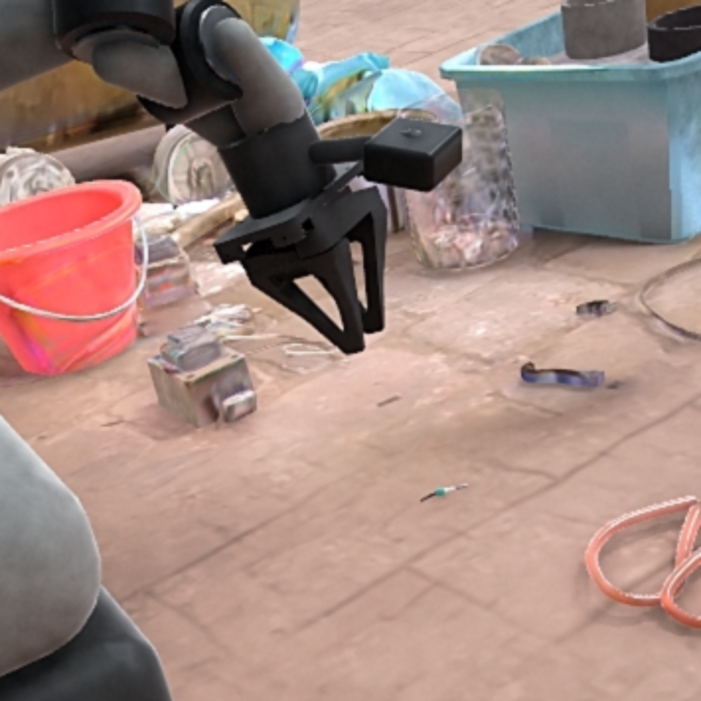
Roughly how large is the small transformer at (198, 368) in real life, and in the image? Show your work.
Actual span ≈ 8.2 cm
Edges: (186, 325), (214, 422)
Span in pixels = √((214 − 186)² + (422 − 325)²) = 101 px
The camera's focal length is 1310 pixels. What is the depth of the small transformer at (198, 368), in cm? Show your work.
Depth = focal length × actual span ÷ span in pixels = 1310 × 8.2 ÷ 101 = 106.4 cm
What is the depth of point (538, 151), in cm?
114.4
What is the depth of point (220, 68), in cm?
70.0
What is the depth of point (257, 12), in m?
1.539
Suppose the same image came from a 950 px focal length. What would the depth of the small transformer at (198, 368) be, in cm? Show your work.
Depth = focal length × actual span ÷ span in pixels = 950 × 8.2 ÷ 101 = 77.1 cm
